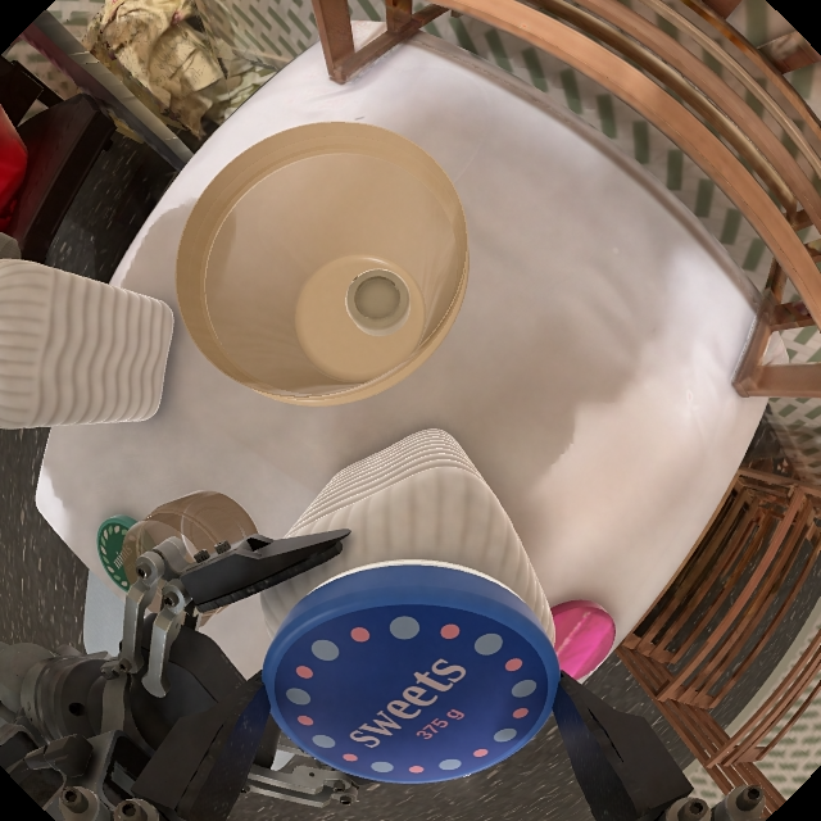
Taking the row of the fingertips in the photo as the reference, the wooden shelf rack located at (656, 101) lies above it.
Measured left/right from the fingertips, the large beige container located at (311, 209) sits 2.4 inches to the left.
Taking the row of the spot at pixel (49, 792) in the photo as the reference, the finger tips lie above it.
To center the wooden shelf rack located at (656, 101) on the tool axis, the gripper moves 5.7 inches to the right and 10.3 inches up.
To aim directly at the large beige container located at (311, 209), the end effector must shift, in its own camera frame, up.
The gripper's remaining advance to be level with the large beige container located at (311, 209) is 4.5 inches.
